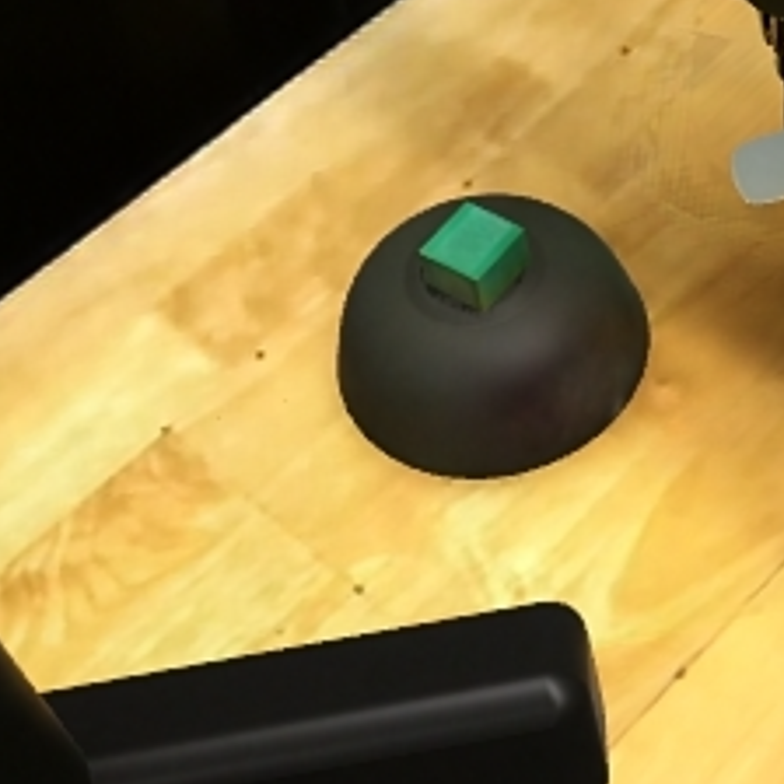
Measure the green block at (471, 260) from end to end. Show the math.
Real size ≈ 4.7 cm
Endpoints: (445, 289), (508, 220)
Apparent size = √((508 − 445)² + (289 − 220)²) = 93 px
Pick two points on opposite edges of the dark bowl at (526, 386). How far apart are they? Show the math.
Real size ≈ 15.8 cm
Endpoints: (378, 449), (594, 232)
Apparent size = √((594 − 378)² + (449 − 232)²) = 306 px
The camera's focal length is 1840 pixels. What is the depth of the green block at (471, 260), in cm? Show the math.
Depth = focal length × real size / apparent size = 1840 × 4.7 / 93 = 93.0 cm
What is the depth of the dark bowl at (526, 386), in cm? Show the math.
Depth = focal length × real size / apparent size = 1840 × 15.8 / 306 = 95.0 cm
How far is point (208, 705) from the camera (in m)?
0.315
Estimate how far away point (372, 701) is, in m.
0.308
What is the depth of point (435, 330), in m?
0.913
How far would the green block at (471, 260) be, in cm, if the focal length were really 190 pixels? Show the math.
Depth = focal length × real size / apparent size = 190 × 4.7 / 93 = 9.6 cm
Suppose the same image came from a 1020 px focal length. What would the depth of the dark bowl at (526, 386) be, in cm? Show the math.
Depth = focal length × real size / apparent size = 1020 × 15.8 / 306 = 52.7 cm
